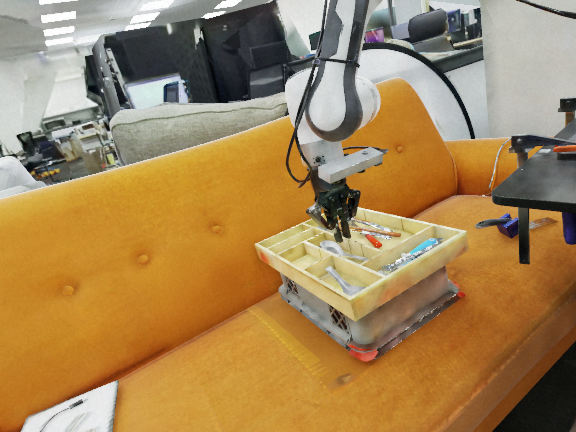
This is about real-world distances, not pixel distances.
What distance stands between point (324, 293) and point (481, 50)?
1.694 metres

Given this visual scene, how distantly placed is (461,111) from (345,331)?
1.399 metres

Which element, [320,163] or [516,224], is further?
[516,224]

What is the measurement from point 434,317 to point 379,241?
0.709 ft

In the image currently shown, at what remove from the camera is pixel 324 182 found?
2.491 ft

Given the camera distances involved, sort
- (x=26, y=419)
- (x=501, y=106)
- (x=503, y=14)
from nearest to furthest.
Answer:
(x=26, y=419)
(x=503, y=14)
(x=501, y=106)

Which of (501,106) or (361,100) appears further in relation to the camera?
(501,106)

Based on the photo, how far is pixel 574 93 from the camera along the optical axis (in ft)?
3.698

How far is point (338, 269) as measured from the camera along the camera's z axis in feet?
2.675

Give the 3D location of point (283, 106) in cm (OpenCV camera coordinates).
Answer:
(-1.1, -40.3, 139.6)

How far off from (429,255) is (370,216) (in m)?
0.325

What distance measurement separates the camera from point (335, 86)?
0.589 meters

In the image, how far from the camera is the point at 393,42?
158.1cm

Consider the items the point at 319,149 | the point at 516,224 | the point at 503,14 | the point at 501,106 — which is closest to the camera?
the point at 319,149

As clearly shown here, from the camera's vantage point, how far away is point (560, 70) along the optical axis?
1.136 meters

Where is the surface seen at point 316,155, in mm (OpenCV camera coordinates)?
(59, -118, 737)

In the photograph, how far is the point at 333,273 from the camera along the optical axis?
2.548 ft

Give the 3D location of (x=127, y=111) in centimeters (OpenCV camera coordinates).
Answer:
(-53.2, -35.0, 132.2)

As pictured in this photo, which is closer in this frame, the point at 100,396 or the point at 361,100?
the point at 361,100

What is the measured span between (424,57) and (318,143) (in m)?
1.168

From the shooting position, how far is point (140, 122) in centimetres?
129.5

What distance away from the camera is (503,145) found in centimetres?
123.0

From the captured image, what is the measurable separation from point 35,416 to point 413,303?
82.3 cm
